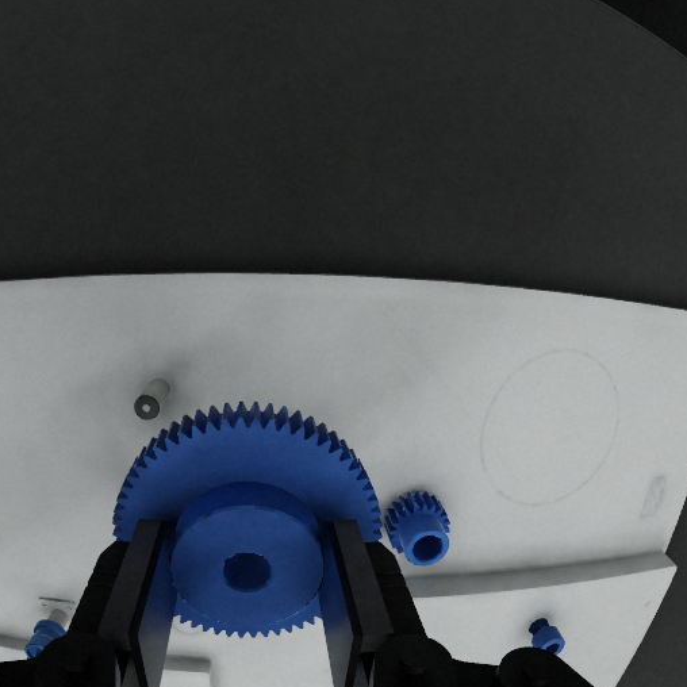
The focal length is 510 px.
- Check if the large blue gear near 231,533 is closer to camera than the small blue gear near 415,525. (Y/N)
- Y
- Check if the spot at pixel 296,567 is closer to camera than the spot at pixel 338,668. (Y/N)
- N
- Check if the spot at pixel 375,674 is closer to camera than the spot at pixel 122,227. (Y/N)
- Y
